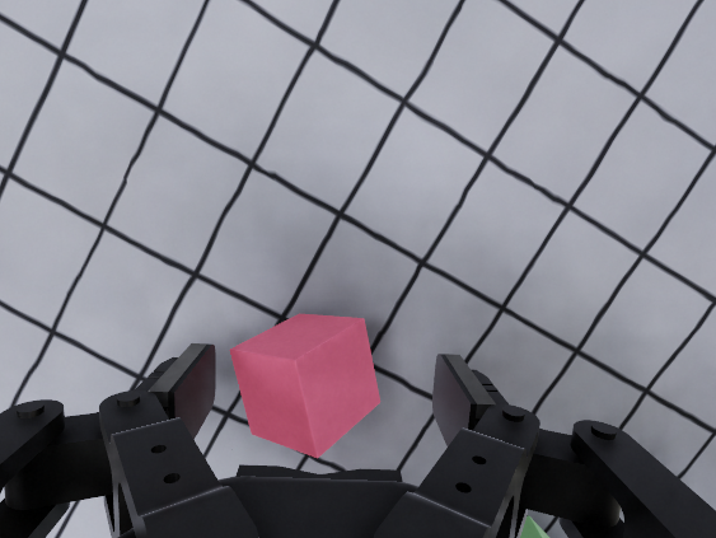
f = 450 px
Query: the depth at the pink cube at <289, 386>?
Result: 13.8cm
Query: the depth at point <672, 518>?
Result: 7.6cm
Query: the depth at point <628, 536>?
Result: 8.3cm
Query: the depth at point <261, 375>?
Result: 14.5cm
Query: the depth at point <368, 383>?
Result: 16.0cm
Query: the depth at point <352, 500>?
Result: 7.6cm
